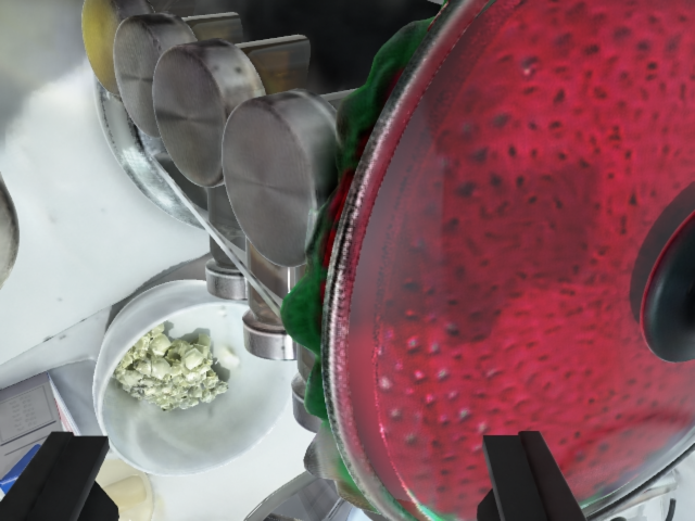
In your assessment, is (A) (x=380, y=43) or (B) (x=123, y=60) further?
(B) (x=123, y=60)

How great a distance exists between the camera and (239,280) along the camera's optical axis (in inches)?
16.43

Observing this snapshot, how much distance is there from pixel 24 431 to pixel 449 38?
381mm

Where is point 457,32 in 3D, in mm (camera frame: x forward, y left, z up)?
(181, -25, 52)

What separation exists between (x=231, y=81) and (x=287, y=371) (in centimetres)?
30.5

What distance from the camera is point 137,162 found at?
429mm

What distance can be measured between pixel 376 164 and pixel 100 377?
320mm

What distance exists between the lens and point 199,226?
473mm

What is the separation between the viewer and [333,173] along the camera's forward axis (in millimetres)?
198

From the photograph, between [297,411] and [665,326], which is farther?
[297,411]

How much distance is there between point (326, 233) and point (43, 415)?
13.33 inches

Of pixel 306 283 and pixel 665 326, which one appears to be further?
pixel 665 326

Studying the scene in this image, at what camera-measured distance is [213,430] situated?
536 millimetres

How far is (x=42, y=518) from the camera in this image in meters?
0.144

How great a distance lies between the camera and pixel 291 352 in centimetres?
37.2

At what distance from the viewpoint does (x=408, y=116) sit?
184mm

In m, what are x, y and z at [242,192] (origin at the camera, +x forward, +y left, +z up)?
(0.224, 0.029, 0.019)

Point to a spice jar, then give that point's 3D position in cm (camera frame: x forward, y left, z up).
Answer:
(273,150), at (20.5, 1.9, 2.8)
